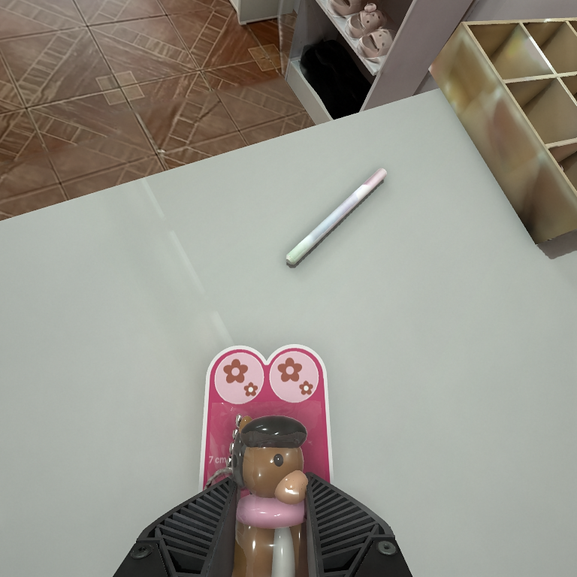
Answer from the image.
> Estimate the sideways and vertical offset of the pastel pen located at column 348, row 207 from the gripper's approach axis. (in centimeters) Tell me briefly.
Move 5.4 centimeters to the right and 16.9 centimeters up.
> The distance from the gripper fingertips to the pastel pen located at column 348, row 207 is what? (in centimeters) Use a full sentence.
Distance from the claw tips to the pastel pen located at column 348, row 207 is estimated at 20.3 centimeters.
